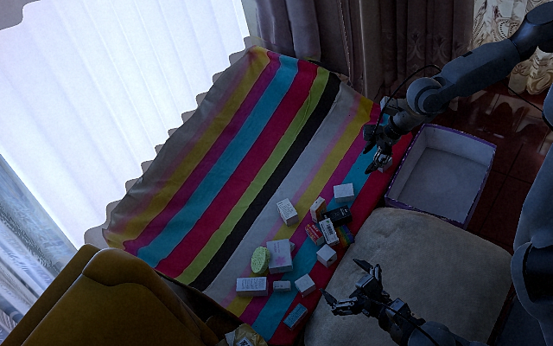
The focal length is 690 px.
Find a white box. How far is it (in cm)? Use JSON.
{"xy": [289, 216], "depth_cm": 204.0}
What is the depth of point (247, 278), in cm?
195.0
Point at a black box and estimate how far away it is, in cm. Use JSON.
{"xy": [338, 214], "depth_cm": 202.2}
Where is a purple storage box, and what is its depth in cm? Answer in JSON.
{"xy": [436, 168], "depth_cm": 223.9}
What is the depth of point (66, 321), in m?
1.46
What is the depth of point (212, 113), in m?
2.22
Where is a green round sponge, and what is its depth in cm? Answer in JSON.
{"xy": [261, 255], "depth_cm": 196.6}
